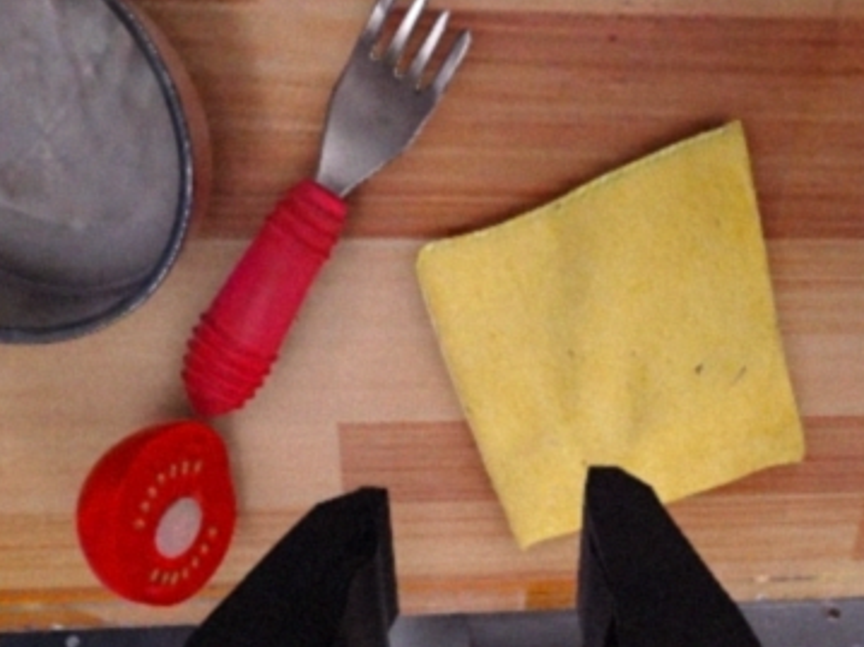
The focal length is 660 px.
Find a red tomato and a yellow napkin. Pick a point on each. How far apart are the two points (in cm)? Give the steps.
Red tomato: at (167, 477), depth ≈ 18.7 cm
Yellow napkin: at (586, 299), depth ≈ 19.9 cm
Gap in the image plane ≈ 13.2 cm
Depth gap = 19.9 - 18.7 = 1.2 cm
Straight-line distance = sqrt(gap in the image plane^2 + depth gap^2) = sqrt(13.2^2 + 1.2^2) = 13.3 cm
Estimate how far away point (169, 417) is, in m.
0.21
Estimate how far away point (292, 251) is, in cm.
18.1
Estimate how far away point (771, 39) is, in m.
0.18
